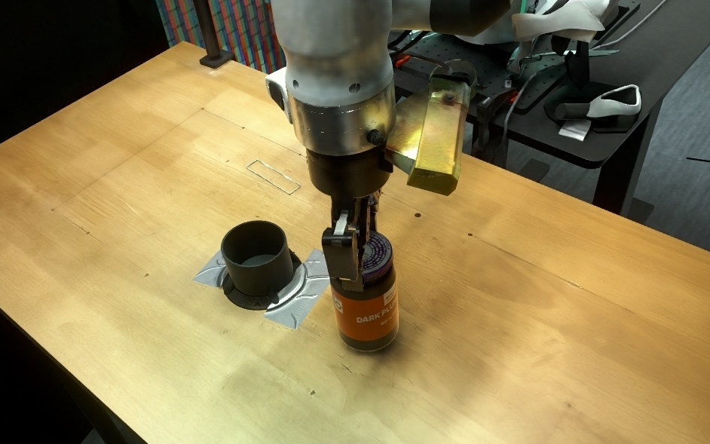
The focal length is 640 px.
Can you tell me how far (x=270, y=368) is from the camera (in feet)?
2.375

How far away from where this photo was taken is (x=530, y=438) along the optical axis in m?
0.645

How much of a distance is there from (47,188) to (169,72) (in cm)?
34.4

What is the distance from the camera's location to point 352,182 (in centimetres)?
54.4

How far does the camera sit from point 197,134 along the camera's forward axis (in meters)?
1.057

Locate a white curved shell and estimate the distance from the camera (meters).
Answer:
(579, 1), 0.897 meters

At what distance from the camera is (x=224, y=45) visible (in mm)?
1722

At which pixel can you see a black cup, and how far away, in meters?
[246,270], 0.752 meters

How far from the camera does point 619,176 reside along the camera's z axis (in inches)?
57.54

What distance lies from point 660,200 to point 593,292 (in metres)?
1.505

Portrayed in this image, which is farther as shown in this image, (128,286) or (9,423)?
(9,423)

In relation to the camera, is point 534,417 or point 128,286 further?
point 128,286

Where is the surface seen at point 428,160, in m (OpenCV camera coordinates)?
(0.057, -0.047, 0.497)

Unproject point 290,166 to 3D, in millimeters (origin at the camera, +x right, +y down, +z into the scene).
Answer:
(-99, -86, 981)

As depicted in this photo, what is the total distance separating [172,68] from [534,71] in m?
0.669

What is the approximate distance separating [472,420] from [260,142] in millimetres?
565

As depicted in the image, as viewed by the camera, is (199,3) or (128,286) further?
(199,3)

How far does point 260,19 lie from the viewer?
5.874 ft

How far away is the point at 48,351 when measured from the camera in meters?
0.762
